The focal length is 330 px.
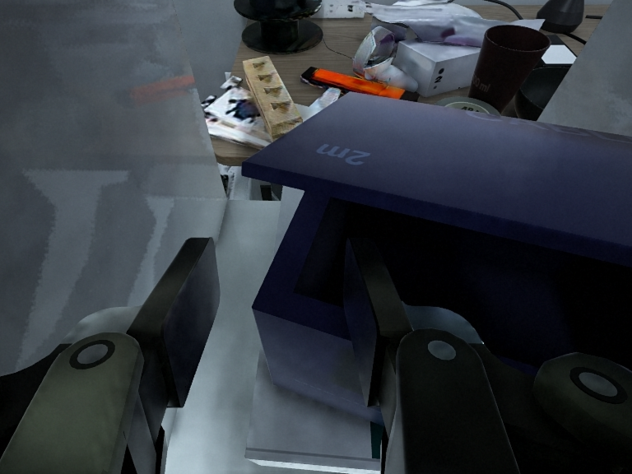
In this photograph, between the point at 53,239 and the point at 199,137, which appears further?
the point at 199,137

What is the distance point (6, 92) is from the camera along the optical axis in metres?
0.099

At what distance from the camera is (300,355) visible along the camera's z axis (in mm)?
131

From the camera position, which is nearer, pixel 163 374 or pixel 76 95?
pixel 163 374

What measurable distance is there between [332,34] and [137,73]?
77.3 centimetres

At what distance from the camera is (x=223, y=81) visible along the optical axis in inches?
43.24

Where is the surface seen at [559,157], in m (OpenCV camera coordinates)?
(0.078, -0.026, 0.112)

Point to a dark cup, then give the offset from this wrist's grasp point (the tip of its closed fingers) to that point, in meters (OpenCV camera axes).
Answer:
[504, 62], offset (0.284, -0.264, 0.410)

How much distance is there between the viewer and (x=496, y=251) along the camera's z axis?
233 millimetres

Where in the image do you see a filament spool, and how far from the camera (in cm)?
[267,32], 76.2 cm

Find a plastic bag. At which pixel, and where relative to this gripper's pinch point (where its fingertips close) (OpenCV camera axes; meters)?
(472, 31), offset (0.306, -0.401, 0.559)

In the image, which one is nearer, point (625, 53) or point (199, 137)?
point (625, 53)

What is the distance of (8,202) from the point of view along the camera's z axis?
10.0 cm

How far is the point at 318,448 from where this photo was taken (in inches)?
6.83

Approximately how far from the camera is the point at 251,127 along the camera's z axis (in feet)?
1.891

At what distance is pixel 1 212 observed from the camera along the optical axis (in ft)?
0.320

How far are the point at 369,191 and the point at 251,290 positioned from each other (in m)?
0.255

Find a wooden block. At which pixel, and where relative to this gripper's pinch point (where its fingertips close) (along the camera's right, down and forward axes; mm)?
(269,99), offset (-72, -245, 466)

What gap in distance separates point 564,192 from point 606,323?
0.526 ft

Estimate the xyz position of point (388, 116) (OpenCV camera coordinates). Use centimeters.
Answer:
(2.8, -4.9, 13.7)

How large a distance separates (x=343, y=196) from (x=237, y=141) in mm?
529
